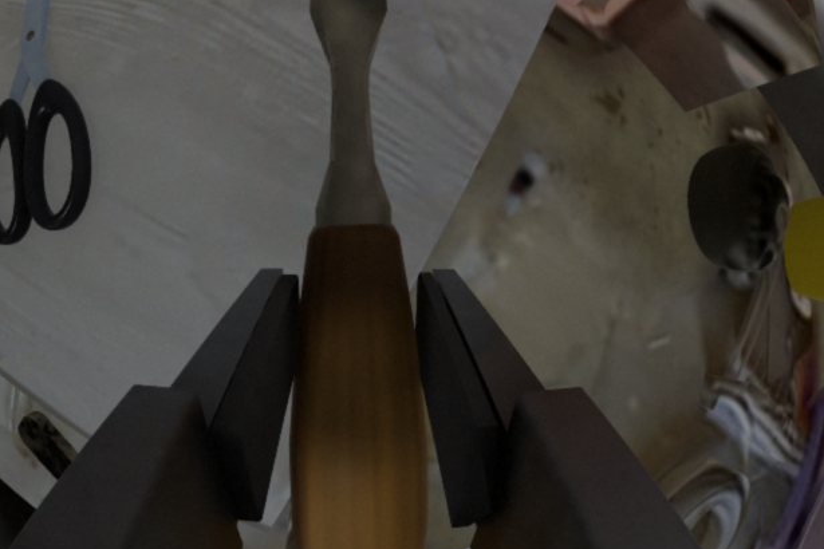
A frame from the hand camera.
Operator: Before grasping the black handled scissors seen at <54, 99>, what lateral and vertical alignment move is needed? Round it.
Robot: Getting the TCP in line with the black handled scissors seen at <54, 99> takes 13 centimetres left and 6 centimetres up.
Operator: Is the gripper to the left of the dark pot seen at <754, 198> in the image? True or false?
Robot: True.
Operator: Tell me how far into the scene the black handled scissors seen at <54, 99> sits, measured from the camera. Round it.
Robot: The camera is separated from the black handled scissors seen at <54, 99> by 14 centimetres.
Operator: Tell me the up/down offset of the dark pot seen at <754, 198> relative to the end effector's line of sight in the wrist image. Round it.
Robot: In the gripper frame, the vertical correction needed to align with the dark pot seen at <754, 198> is 2 centimetres up.
